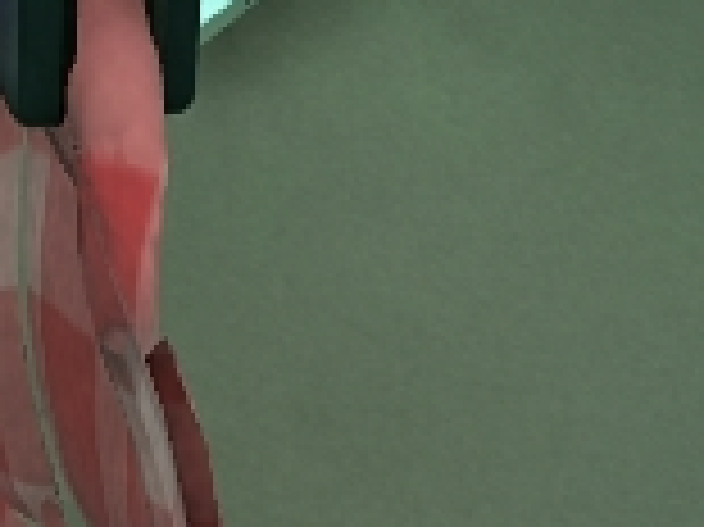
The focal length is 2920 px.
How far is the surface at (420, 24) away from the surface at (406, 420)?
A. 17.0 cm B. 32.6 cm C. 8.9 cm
A.
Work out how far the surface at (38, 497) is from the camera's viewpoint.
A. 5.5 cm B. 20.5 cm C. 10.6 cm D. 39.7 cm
D.
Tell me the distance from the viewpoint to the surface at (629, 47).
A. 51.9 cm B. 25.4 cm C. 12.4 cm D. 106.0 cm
D.
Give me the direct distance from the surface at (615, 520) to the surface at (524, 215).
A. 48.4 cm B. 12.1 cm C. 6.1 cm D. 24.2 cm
B.
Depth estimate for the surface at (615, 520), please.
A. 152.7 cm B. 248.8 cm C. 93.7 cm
C.
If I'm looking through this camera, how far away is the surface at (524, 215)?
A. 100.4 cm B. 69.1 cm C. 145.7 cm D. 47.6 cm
A.
